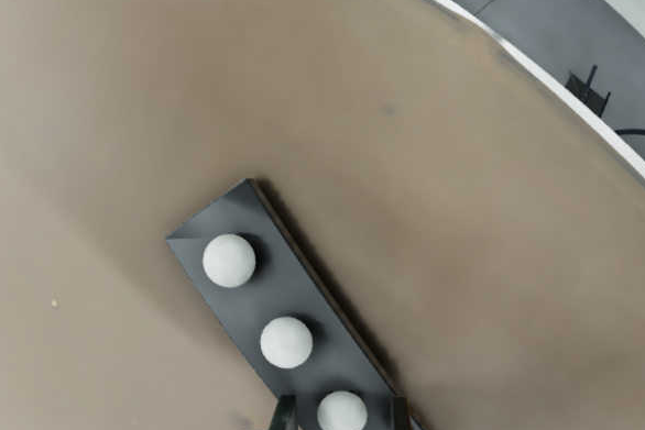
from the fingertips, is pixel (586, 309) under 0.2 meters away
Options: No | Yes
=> Yes
